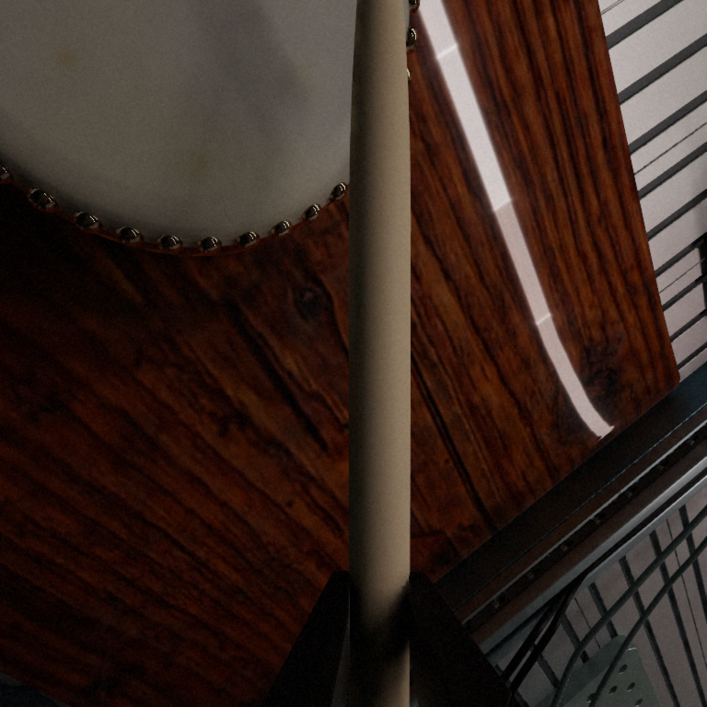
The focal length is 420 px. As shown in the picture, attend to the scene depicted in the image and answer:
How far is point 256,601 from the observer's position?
0.347 meters

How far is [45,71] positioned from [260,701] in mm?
473

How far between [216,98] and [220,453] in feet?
0.755

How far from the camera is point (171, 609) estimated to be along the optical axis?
0.323 meters

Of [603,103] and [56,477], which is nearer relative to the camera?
[56,477]

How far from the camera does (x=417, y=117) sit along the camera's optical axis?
0.273 m

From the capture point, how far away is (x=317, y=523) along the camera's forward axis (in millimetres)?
344

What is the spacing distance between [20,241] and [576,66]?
14.77 inches

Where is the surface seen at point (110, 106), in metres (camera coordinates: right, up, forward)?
(-0.072, 0.073, 0.124)

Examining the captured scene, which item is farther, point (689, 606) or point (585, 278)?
point (689, 606)

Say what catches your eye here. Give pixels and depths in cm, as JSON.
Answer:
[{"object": "wooden drumstick", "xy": [377, 44], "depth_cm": 9.6}]

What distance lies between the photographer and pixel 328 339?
29.9 centimetres

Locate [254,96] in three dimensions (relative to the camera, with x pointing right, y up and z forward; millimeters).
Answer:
(-32, 83, 135)

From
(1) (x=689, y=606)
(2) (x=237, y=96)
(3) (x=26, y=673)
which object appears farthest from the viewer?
(1) (x=689, y=606)

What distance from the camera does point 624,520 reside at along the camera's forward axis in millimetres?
374

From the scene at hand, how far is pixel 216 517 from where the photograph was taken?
312mm

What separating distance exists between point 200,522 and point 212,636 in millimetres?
113

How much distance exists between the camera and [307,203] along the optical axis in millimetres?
156
